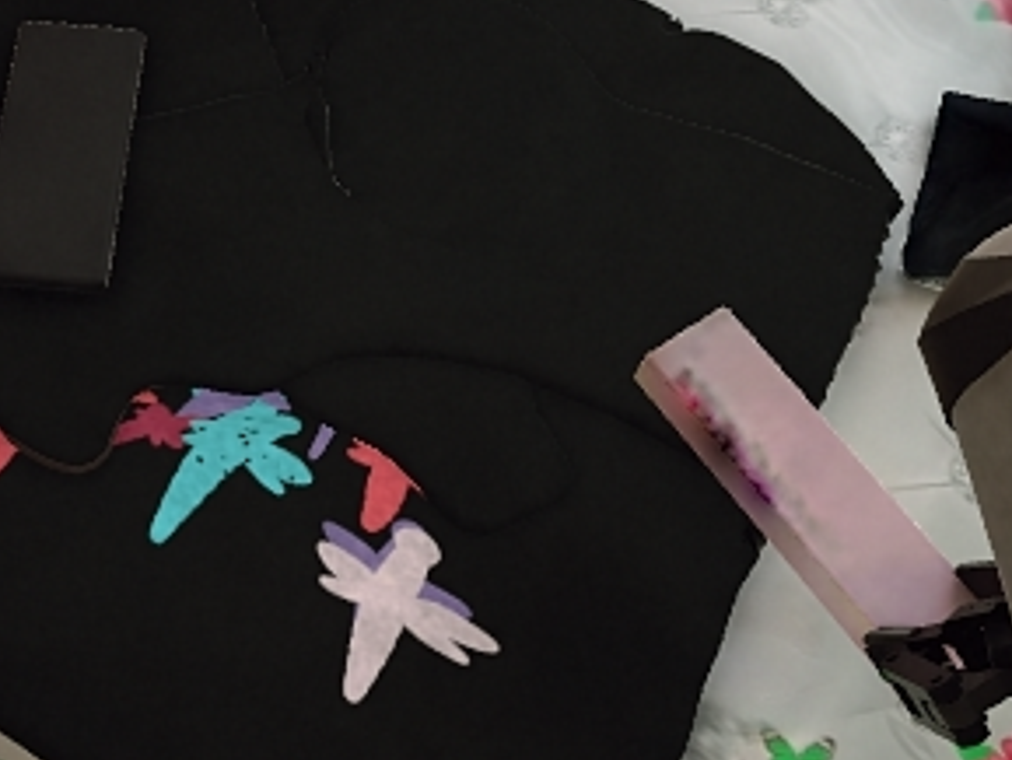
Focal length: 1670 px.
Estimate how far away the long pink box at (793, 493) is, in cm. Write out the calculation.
Physical size ≈ 5.2 cm
Opposite edges: (756, 524), (847, 448)
Size in pixels = √((847 − 756)² + (524 − 448)²) = 119 px
Distance = focal length × physical size / size in pixels = 1670 × 5.2 / 119 = 73.0 cm
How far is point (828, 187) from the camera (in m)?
0.92
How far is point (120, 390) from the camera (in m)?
0.84
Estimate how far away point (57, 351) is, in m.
0.85
